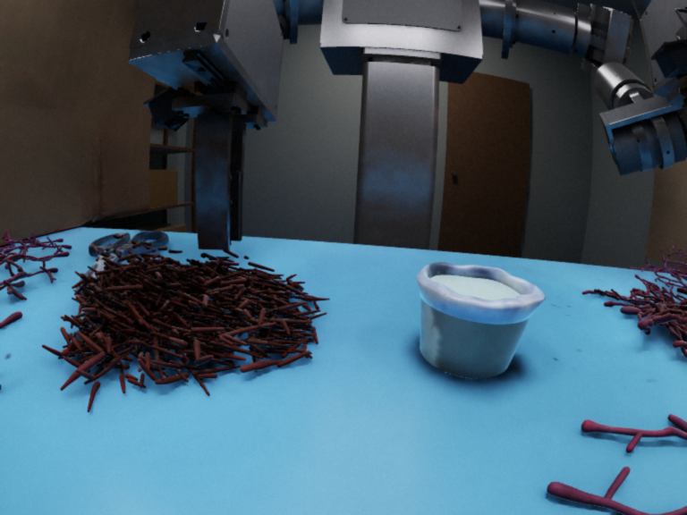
The twig located at (555, 491) from the cup located at (470, 334), distance in millimeters?
Answer:
64 mm
Between the cup located at (470, 334) and the spot at pixel (144, 123), what's closest to the camera?
Answer:
The cup located at (470, 334)
Of the spot at pixel (164, 408) and the twig located at (555, 491), is the latter farther from the camera?
Answer:
No
What distance separates the spot at pixel (164, 408) from the spot at pixel (307, 396) in millimeters?
Answer:
51 mm
Work out how much farther the spot at pixel (420, 147) lies from the camera than the spot at pixel (173, 234) does. Report lengths in millimeters.
Answer:
151 mm
I need to know: is the spot at pixel (19, 299) over 76 mm from the camera?
Answer:
Yes
Give the depth of the spot at pixel (307, 396) relative to the camera. Report lengths in millimeters.
Answer:
101 mm
